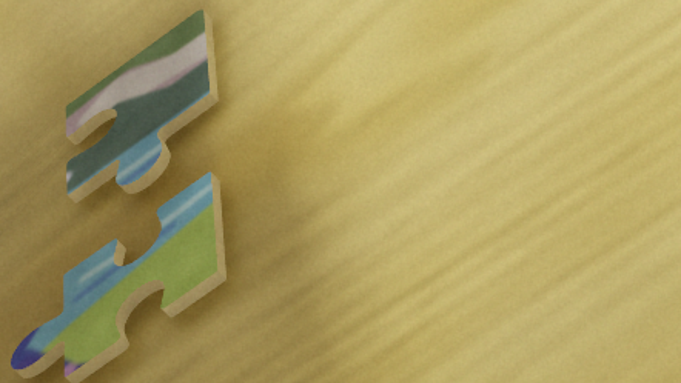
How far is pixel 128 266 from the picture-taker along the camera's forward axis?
1.969ft

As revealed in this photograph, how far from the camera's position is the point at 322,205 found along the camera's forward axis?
0.579 metres

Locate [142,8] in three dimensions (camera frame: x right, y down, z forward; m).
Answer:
(-0.033, -0.031, 0.668)

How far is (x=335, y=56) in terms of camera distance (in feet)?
2.000

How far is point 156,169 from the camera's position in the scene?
61.9 cm

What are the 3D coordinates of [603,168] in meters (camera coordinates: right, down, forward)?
(0.035, -0.003, 0.535)

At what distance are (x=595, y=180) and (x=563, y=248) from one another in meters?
0.012

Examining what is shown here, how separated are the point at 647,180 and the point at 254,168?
9.3 centimetres

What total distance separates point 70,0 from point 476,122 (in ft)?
0.466

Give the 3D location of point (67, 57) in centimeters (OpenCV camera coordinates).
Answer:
(-4.6, -2.3, 67.4)

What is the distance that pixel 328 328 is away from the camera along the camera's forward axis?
1.816 ft

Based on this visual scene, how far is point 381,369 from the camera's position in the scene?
0.537 meters

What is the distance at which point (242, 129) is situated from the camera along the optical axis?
61.3 cm

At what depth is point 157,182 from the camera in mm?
620

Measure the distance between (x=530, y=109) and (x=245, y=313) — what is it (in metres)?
0.052

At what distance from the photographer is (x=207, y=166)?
2.008 feet
